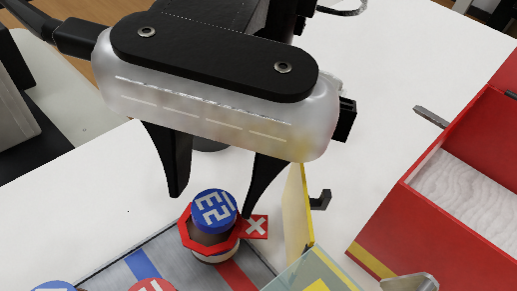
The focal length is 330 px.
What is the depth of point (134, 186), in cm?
31.8
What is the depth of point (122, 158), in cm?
33.6
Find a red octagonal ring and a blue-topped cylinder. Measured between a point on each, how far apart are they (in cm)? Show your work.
Red octagonal ring: pixel (251, 227), depth ≈ 25.4 cm
Blue-topped cylinder: pixel (219, 217), depth ≈ 23.3 cm
Difference in the image plane ≈ 2.4 cm
Depth difference = 25.4 - 23.3 = 2.1 cm
Distance = √(difference in the image plane² + depth difference²) = √(2.4² + 2.1²) = 3.2 cm
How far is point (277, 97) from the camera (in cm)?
9.9
